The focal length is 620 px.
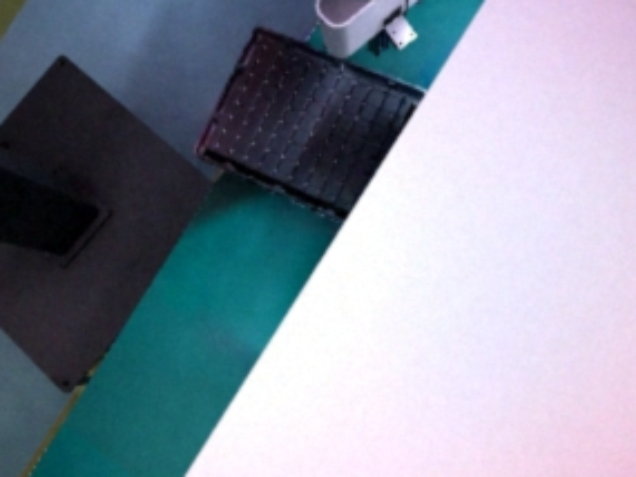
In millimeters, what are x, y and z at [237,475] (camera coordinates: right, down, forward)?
(-49, 146, 380)

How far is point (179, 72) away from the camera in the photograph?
68.57 inches

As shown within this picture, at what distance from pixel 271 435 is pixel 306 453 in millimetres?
24

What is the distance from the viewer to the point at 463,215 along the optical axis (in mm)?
389

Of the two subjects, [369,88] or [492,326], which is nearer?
[492,326]

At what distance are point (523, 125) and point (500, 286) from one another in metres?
0.100

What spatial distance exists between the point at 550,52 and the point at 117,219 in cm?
115.7

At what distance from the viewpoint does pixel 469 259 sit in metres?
0.385

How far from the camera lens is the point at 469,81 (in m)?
0.401

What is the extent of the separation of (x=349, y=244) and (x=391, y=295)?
4.1cm

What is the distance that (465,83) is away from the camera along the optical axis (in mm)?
401

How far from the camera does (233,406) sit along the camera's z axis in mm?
386

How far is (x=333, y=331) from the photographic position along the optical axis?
1.269 feet

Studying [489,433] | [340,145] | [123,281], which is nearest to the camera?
[489,433]

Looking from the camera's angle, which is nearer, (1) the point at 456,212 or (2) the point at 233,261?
(1) the point at 456,212

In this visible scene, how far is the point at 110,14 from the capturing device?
1.791 meters

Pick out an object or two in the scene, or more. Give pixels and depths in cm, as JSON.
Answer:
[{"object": "black tray", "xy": [367, 137], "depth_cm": 90.3}]

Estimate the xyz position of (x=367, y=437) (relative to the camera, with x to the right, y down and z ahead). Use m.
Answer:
(0.029, 0.120, 0.376)
